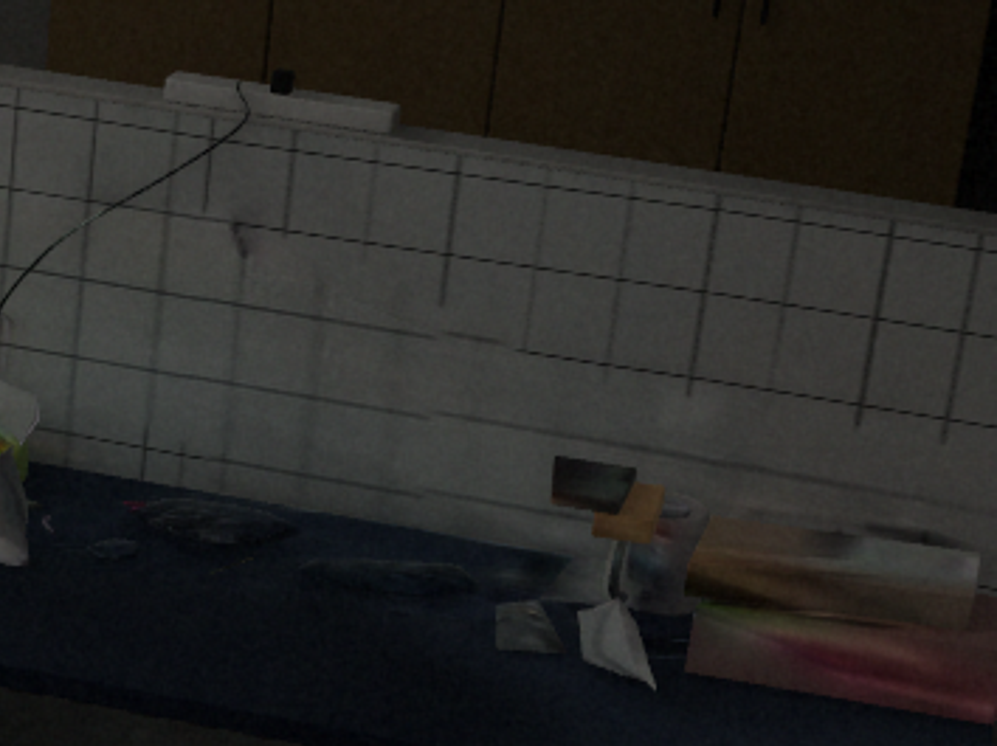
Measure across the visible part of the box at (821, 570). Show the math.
True span ≈ 30.6 cm
Opposite edges: (693, 554), (973, 589)
Apparent span = √((973 - 693)² + (589 - 554)²) = 282 px
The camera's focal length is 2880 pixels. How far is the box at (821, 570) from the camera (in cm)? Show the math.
Depth = focal length · true span / apparent span = 2880 · 30.6 / 282 = 312.5 cm
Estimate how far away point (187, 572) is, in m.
3.30
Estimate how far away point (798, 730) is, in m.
3.06
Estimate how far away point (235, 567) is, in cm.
333.6
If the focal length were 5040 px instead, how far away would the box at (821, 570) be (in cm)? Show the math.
Depth = focal length · true span / apparent span = 5040 · 30.6 / 282 = 546.9 cm
